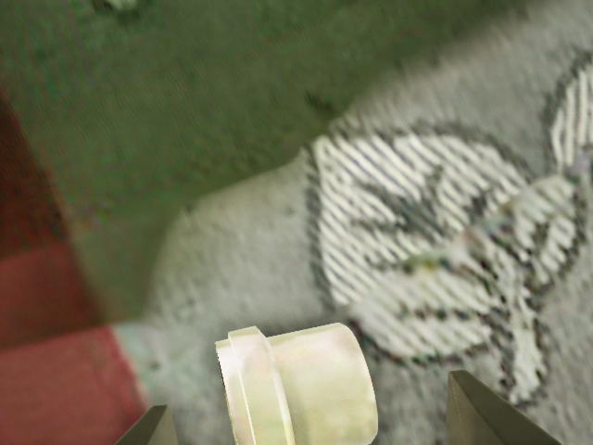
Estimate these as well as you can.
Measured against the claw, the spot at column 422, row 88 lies right.
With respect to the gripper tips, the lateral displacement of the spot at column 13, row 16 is 2.3 in to the left.
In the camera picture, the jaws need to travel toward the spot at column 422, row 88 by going up.
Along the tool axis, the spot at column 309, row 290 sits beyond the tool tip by 0.9 in.
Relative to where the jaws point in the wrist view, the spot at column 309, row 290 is 0.4 in up.
